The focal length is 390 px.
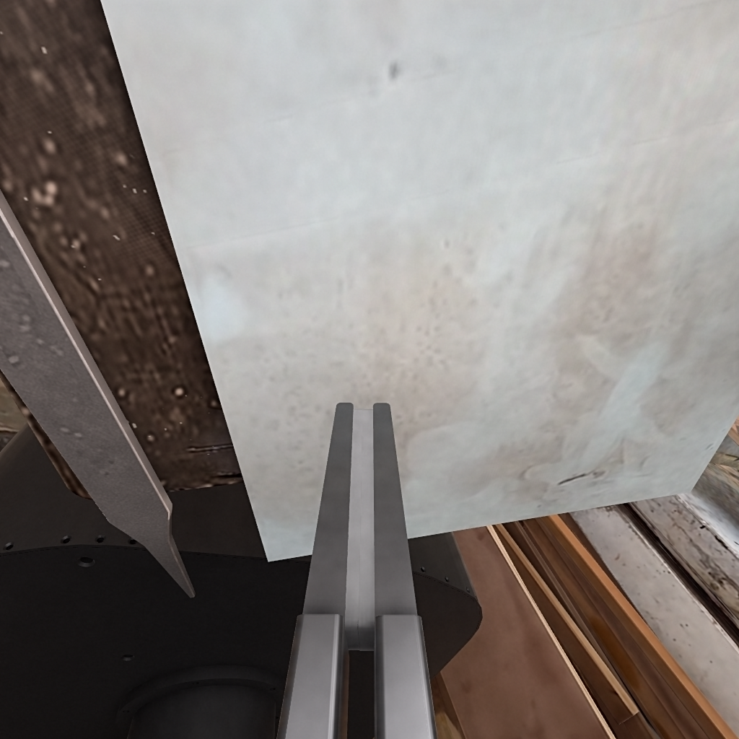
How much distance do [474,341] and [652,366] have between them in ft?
0.283

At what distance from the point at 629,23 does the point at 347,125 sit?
0.078 meters

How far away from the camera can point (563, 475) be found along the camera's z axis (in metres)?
0.198

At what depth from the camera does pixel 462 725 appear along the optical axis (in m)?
0.680

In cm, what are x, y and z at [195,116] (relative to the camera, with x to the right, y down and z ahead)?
(-4.3, -6.3, 9.6)

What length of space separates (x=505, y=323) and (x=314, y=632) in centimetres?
11.8

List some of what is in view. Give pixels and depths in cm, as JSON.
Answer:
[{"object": "grey steel flat file", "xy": [95, 434], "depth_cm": 15.4}, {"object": "leaning plank", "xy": [636, 723], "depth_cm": 67.0}, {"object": "thin wooden batten", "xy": [595, 576], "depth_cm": 67.9}]

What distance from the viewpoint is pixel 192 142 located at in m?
0.099

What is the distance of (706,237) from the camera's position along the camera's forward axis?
13.8 cm

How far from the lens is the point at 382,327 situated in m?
0.136

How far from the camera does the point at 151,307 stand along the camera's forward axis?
0.446 feet

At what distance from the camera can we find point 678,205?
0.424 ft

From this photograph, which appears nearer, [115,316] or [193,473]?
[115,316]

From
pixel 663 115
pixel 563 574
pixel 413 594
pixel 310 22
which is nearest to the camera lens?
pixel 413 594

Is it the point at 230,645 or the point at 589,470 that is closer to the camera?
the point at 589,470

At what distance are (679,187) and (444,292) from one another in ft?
0.271

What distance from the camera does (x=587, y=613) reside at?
804 mm

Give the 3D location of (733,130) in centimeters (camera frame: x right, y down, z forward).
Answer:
(11.2, -7.4, 11.9)
